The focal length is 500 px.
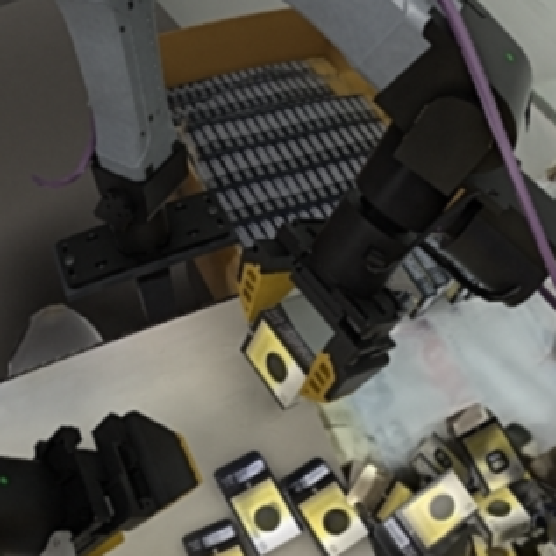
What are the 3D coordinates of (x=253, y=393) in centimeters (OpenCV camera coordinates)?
(-2.4, 11.7, 50.2)

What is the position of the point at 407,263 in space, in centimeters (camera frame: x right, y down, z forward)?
(14.4, -1.9, 54.8)

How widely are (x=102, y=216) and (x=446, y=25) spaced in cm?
38.2

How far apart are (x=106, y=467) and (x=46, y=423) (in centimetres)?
27.5

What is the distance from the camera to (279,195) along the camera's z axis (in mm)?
766

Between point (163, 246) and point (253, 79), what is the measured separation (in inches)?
22.73

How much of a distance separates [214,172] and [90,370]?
399mm

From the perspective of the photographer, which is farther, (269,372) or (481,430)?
(481,430)

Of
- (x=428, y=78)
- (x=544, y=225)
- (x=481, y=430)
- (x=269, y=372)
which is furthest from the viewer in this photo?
(x=481, y=430)

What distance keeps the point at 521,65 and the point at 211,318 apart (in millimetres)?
405

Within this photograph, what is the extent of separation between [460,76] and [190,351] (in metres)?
0.396

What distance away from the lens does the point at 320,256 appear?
32.8 cm

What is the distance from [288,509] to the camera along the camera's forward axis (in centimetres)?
42.6

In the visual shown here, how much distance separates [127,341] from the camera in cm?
51.9

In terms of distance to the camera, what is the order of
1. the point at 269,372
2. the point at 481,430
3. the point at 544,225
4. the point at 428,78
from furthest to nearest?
the point at 481,430, the point at 269,372, the point at 544,225, the point at 428,78

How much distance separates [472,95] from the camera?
212 mm

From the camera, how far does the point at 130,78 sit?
343mm

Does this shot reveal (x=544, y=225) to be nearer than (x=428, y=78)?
No

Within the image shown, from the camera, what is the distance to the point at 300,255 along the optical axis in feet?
1.092

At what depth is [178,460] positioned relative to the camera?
0.860 ft

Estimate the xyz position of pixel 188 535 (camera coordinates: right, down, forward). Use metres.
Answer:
(-0.076, 0.234, 0.410)

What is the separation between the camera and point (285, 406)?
394 mm
